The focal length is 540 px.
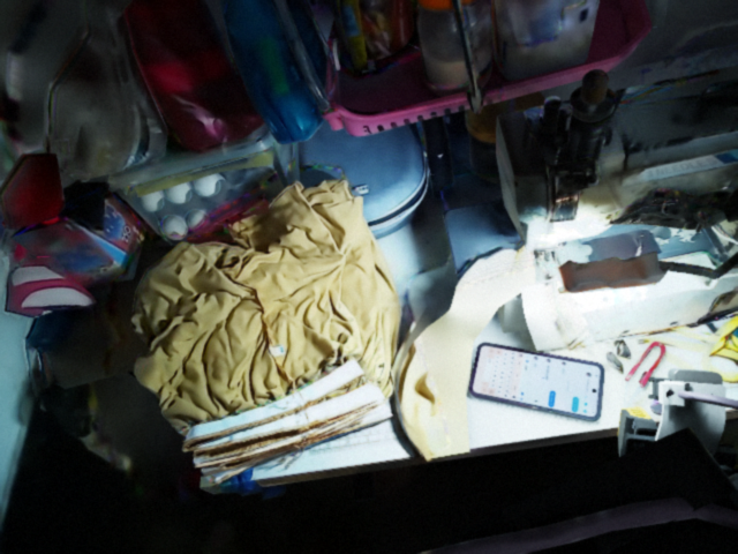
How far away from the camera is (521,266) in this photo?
669mm

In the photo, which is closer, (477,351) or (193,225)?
(477,351)

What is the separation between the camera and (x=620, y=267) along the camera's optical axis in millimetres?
466

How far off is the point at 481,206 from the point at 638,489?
0.555m

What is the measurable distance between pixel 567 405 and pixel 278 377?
0.370m

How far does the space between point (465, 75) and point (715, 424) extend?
45.1 centimetres

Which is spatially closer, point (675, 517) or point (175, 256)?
point (675, 517)

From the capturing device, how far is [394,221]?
0.815m

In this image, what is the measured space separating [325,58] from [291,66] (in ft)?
0.186

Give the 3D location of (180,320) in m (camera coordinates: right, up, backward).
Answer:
(-0.270, -0.062, -0.780)

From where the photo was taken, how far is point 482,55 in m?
0.634

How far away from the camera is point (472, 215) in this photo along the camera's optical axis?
74.0 cm

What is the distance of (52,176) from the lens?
29.97 inches

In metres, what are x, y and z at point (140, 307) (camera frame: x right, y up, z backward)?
(-0.344, -0.046, -0.819)

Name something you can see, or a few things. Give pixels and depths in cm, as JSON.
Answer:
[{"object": "smartphone", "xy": [520, 380], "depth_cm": 70.8}, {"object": "clear bag", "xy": [97, 64], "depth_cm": 67.8}]

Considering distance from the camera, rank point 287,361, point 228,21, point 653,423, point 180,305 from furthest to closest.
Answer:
1. point 180,305
2. point 287,361
3. point 228,21
4. point 653,423

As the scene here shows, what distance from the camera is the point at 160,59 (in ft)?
2.266

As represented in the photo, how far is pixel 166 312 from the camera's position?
2.620 feet
